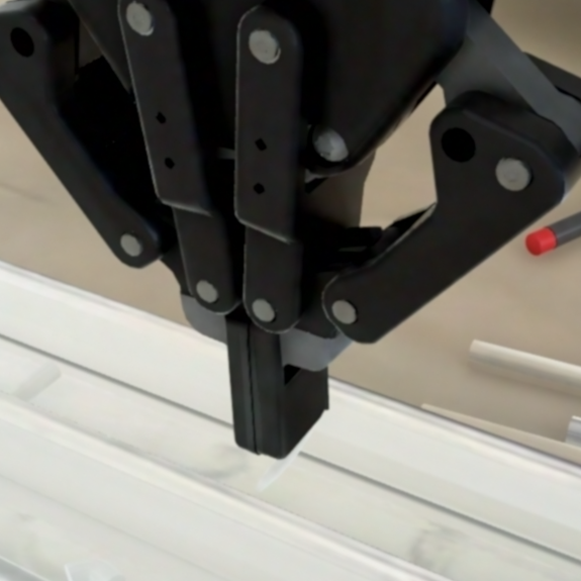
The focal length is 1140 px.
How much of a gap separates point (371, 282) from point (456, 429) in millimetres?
78

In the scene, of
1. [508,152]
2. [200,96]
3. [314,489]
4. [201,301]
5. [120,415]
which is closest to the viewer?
[508,152]

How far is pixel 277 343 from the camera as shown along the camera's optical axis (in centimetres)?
23.2

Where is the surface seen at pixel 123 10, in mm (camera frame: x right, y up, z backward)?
(-29, 48, -197)

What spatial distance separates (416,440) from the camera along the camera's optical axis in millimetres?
273

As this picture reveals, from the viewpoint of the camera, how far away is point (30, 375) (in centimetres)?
31.8

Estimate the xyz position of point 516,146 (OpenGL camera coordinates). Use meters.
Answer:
(0.034, 0.022, -0.173)

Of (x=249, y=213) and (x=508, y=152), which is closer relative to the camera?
(x=508, y=152)

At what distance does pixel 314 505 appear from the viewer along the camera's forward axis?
0.28 meters

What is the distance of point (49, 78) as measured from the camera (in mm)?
222

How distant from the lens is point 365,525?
0.904ft

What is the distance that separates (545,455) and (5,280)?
16.1 centimetres

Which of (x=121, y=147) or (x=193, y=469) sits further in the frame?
(x=193, y=469)

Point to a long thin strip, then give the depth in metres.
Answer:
(540, 372), 0.359 metres

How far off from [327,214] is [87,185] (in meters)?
0.05

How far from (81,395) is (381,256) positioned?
144mm

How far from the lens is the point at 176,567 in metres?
0.27

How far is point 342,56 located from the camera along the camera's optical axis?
0.18 metres
